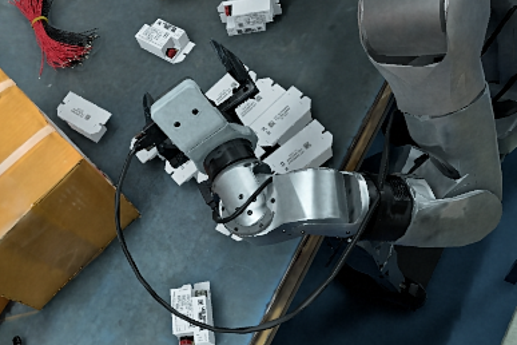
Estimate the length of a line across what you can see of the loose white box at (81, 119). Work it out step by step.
Actual span ≈ 4.2 cm
Edge pixels: (76, 129), (91, 103)
Apparent span = √((91 - 76)² + (129 - 103)²) = 30 px
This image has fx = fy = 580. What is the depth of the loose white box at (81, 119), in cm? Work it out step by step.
Distance = focal length · actual span / apparent span = 580 · 4.2 / 30 = 81.2 cm
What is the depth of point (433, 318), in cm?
129.6
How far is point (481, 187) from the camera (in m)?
0.502
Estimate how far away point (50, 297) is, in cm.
72.7
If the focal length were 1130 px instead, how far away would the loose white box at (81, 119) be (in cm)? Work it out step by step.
Distance = focal length · actual span / apparent span = 1130 · 4.2 / 30 = 158.2 cm
